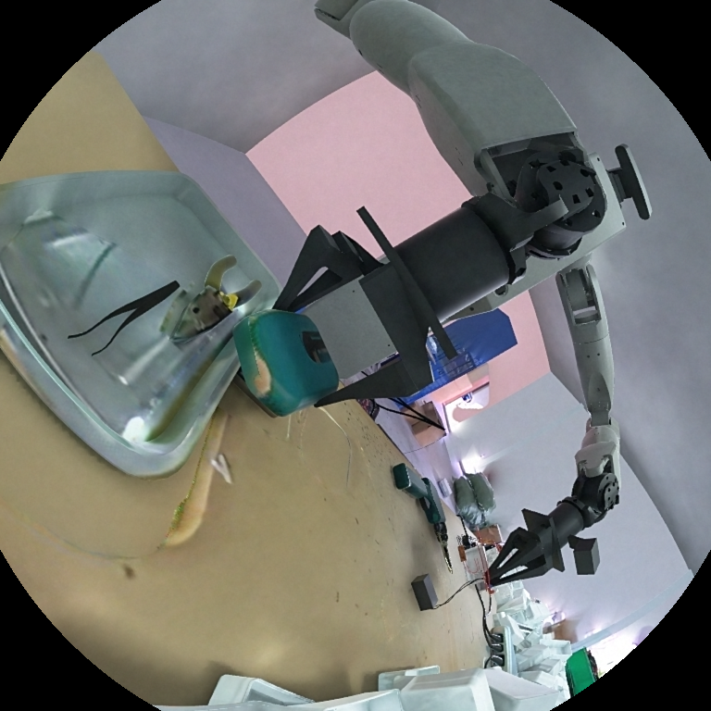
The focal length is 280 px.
The estimated depth of the spot at (588, 563) from the camera is 16.8 cm.
The camera sees the teal rounded block seen at (275, 358) at a depth of 15.7 cm.
The camera is separated from the black tweezers seen at (140, 305) by 15.3 cm.
